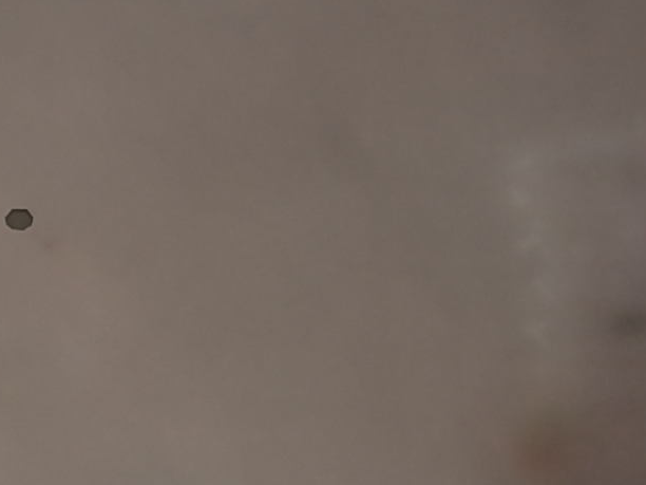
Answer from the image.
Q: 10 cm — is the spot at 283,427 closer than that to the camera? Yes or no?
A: no
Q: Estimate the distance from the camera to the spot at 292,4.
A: The spot at 292,4 sits about 20.7 cm away.
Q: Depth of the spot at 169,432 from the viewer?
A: 26.4 cm or so.
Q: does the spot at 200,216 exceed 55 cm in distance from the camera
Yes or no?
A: no
